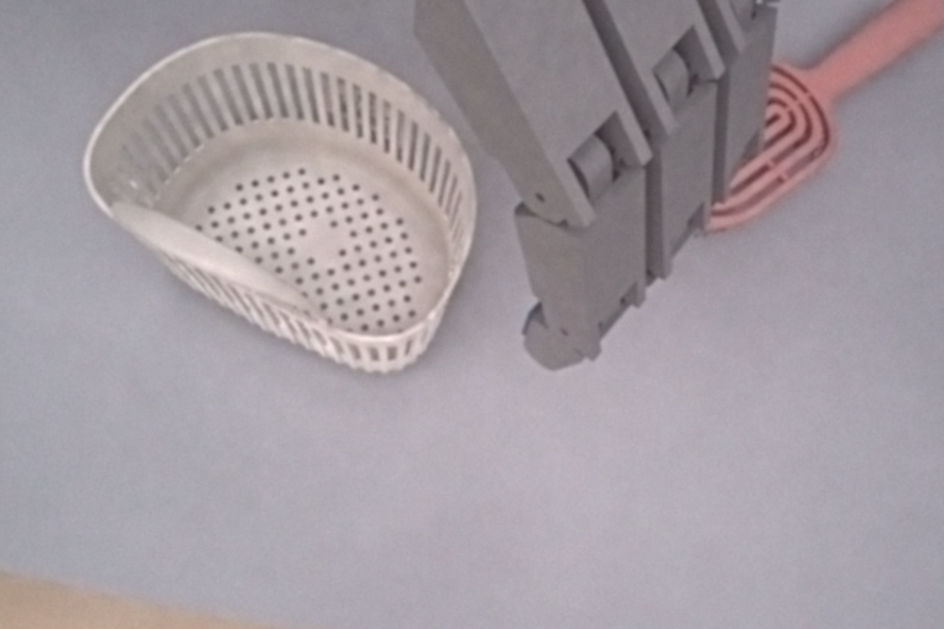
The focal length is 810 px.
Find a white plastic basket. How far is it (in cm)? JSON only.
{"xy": [314, 146], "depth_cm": 44.0}
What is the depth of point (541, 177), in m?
0.179
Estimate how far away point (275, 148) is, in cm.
43.9
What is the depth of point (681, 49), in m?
0.202
